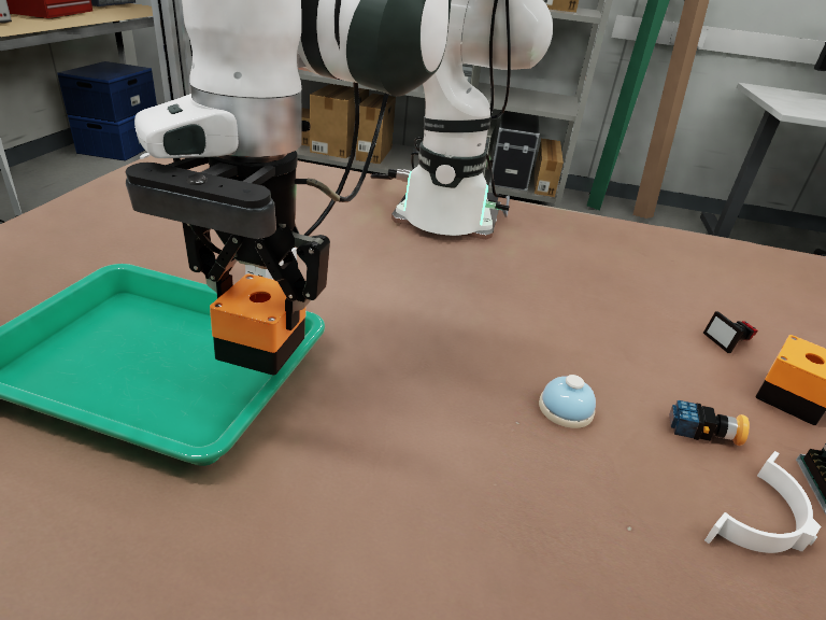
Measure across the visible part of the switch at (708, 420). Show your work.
True size ≈ 3.9 cm
Endpoints: (704, 440), (712, 408)
Size in pixels = √((712 - 704)² + (440 - 408)²) = 33 px
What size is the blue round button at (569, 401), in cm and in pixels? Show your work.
True size ≈ 6.4 cm
Endpoints: (539, 401), (595, 401)
Size in pixels = 595 - 539 = 56 px
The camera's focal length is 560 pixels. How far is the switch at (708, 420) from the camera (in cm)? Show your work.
Distance from the camera = focal length · true size / size in pixels = 560 · 3.9 / 33 = 66.2 cm
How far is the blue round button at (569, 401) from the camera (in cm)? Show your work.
Distance from the camera = focal length · true size / size in pixels = 560 · 6.4 / 56 = 64.0 cm
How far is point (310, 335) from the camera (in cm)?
68.5
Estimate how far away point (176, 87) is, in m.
1.227
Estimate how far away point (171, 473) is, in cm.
54.3
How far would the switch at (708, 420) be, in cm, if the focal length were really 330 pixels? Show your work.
Distance from the camera = focal length · true size / size in pixels = 330 · 3.9 / 33 = 39.0 cm
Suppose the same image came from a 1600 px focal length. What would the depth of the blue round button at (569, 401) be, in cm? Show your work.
Distance from the camera = focal length · true size / size in pixels = 1600 · 6.4 / 56 = 182.9 cm
